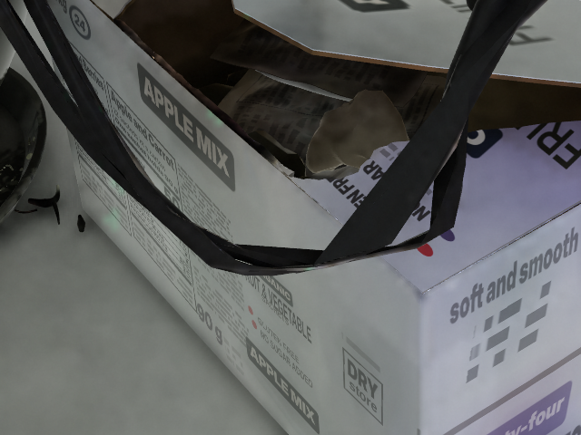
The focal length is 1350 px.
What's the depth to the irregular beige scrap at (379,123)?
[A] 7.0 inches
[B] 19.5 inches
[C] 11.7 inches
[B]
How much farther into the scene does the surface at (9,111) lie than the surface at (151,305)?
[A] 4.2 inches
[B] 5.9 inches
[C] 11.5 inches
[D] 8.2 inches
[A]
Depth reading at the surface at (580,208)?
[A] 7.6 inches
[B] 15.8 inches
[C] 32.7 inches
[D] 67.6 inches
[B]
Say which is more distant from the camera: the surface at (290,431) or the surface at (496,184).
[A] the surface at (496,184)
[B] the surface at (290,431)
[B]
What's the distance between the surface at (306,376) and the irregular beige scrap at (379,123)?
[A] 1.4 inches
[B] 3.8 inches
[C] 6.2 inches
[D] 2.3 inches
[B]
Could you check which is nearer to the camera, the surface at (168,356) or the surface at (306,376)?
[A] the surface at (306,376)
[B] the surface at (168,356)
[A]
